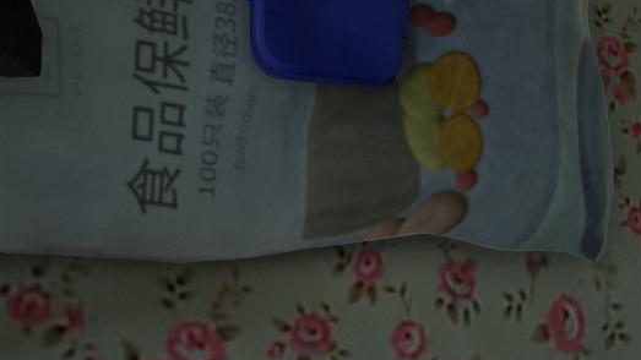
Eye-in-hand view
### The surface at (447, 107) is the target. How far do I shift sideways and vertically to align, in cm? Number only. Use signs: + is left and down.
[-7.9, -6.8]

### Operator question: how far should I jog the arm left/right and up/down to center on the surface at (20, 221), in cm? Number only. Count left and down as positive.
[5.9, -2.0]

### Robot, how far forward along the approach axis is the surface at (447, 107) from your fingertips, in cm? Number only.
14.8

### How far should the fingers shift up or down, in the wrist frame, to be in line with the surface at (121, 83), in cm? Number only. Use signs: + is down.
-6.7

